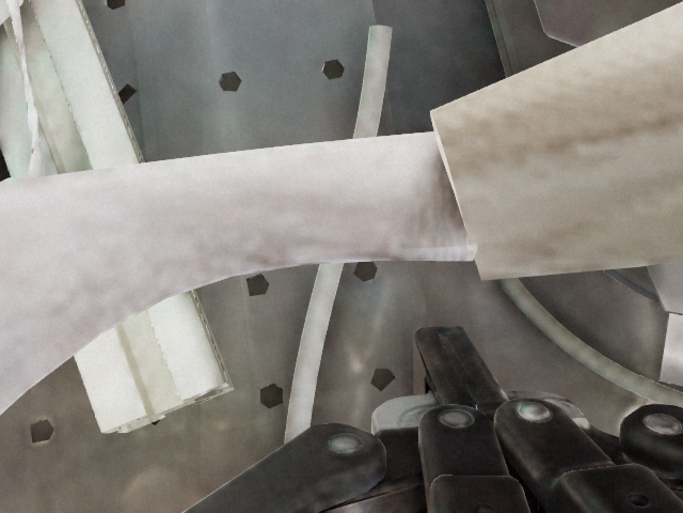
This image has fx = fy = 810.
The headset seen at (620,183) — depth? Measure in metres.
0.037 metres
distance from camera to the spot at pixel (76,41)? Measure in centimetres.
17.0 centimetres
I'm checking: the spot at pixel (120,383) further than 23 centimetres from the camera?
No
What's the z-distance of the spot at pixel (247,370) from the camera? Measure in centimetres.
18.2 centimetres
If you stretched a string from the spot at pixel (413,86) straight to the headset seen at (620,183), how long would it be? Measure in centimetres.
18.1 centimetres
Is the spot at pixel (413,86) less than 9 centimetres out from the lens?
No
